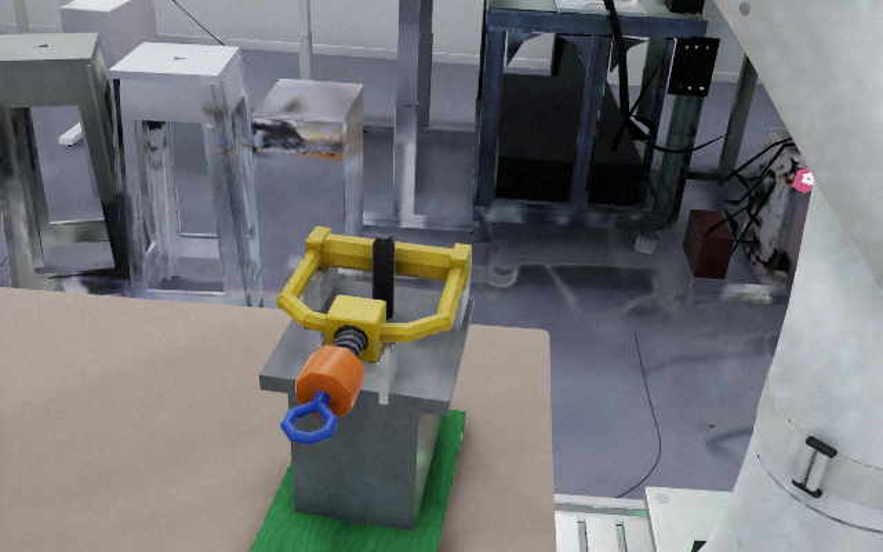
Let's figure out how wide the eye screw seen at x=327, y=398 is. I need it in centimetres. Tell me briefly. Best guess: 2.8 cm.
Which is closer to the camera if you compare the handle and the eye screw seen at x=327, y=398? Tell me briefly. Closer: the eye screw
